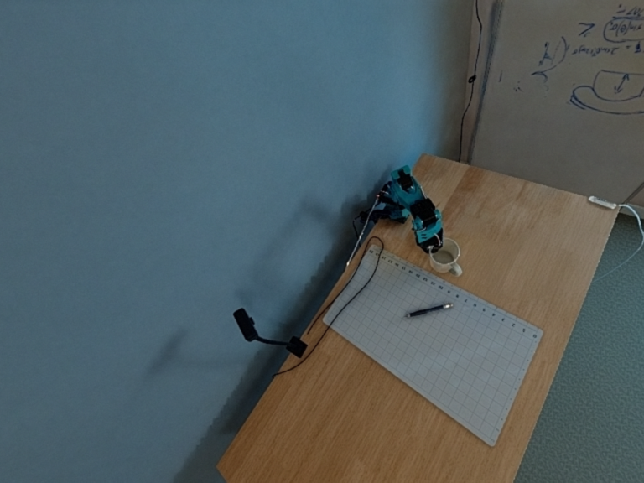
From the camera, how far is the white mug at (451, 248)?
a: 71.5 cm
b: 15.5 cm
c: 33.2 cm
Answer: a
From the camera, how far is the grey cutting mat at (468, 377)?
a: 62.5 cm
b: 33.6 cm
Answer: a
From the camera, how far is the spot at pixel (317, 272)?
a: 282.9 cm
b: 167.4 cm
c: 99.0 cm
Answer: c
